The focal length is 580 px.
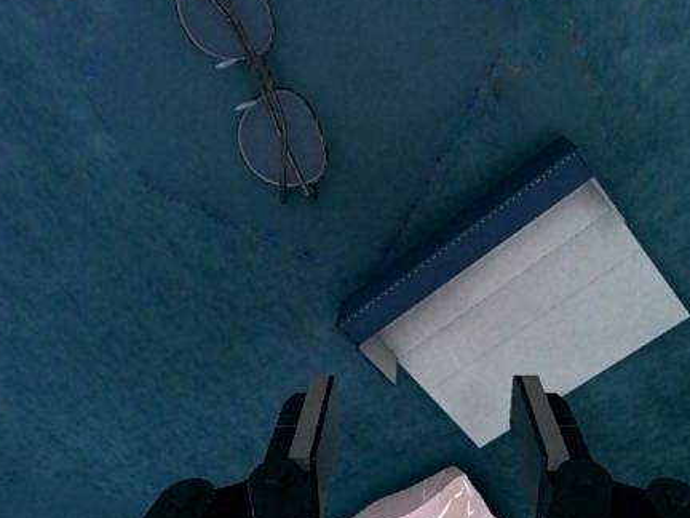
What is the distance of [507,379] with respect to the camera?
343mm

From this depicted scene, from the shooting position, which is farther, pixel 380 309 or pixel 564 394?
pixel 564 394

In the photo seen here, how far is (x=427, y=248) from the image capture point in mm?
301

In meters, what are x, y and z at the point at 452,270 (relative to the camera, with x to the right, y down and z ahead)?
(0.056, 0.006, 0.291)

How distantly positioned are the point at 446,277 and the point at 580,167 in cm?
8.5

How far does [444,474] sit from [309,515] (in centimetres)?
27.2

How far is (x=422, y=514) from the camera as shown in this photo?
0.353 metres

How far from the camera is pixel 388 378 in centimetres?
31.9

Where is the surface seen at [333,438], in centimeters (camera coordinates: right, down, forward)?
(-0.3, 5.2, 16.9)

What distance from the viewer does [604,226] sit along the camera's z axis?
300 millimetres

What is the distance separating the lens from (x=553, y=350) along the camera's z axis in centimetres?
33.2

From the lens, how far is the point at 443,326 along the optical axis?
335 mm

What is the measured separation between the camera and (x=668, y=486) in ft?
0.392

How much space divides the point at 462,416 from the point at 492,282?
9.3cm

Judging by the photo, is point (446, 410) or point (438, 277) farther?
point (446, 410)

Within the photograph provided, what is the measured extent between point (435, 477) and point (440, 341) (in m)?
0.101
